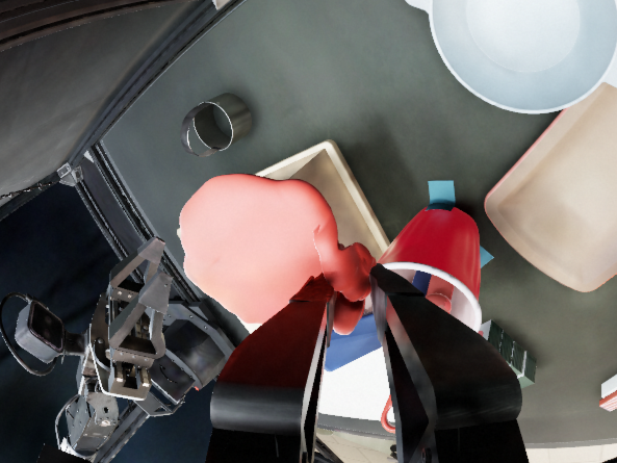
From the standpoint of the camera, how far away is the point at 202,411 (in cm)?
82.6

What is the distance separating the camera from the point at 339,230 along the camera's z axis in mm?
329

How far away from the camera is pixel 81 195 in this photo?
68.2 centimetres

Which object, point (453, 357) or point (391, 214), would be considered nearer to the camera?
point (453, 357)

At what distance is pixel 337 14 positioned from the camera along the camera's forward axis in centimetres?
26.8

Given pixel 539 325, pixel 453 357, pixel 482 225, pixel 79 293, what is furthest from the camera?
pixel 79 293

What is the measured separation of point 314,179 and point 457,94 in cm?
14.0

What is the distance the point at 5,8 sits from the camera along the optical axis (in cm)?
12.0

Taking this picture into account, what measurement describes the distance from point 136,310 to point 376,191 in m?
0.243

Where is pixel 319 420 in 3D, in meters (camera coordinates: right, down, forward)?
(0.019, 0.418, 0.746)

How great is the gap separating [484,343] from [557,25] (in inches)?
9.48

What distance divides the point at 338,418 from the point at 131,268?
544mm

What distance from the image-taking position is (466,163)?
0.288m

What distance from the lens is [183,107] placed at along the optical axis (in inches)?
16.33

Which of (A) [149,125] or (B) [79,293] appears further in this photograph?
(B) [79,293]

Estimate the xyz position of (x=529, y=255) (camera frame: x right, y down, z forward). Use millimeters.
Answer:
(196, 24, 290)

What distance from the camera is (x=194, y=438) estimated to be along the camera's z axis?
78.4 cm
